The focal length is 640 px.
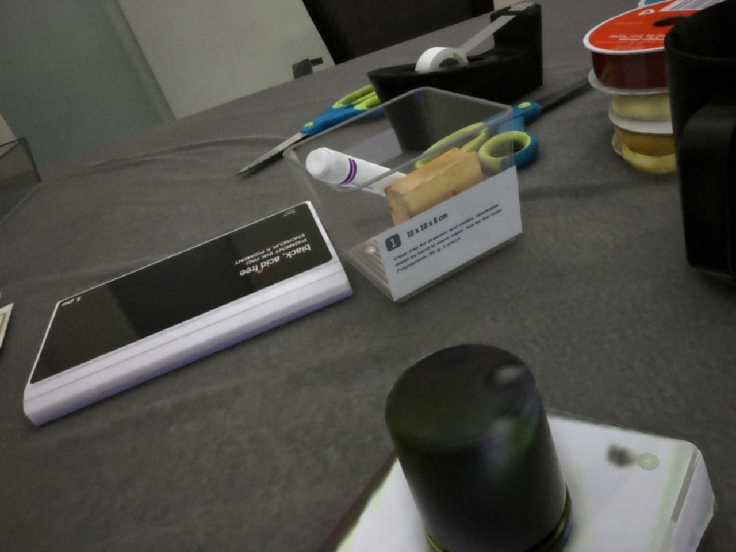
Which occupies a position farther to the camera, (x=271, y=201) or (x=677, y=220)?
(x=271, y=201)

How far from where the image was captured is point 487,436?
12.7cm

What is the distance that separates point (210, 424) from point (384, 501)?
157 millimetres

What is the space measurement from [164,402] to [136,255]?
22.2cm

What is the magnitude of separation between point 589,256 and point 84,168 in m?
0.702

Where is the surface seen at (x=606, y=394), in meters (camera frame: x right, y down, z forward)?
(0.093, 0.046, 0.249)

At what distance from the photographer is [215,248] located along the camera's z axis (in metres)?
0.441

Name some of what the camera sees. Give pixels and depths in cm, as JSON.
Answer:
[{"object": "spool", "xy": [630, 142], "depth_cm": 39.2}, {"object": "clear plastic container", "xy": [463, 171], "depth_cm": 31.6}]

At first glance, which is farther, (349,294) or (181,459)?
(349,294)

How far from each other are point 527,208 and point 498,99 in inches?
6.88

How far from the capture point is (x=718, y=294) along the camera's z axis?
0.276 m

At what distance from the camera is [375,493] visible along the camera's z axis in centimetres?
18.0

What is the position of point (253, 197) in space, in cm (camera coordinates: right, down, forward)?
(-9.9, -6.8, 55.1)

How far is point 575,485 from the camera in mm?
163

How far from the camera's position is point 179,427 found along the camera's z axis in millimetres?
317

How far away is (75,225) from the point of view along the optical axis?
642 millimetres

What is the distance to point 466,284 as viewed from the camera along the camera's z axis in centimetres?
34.1

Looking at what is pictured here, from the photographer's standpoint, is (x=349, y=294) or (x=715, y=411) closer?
(x=715, y=411)
